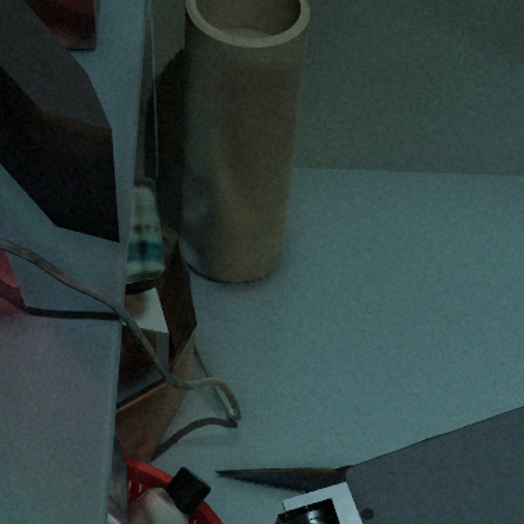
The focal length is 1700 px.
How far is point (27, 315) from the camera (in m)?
0.782
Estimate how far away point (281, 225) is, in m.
1.036
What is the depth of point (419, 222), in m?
1.094
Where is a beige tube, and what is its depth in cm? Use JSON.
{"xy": [248, 201], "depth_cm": 99.7}
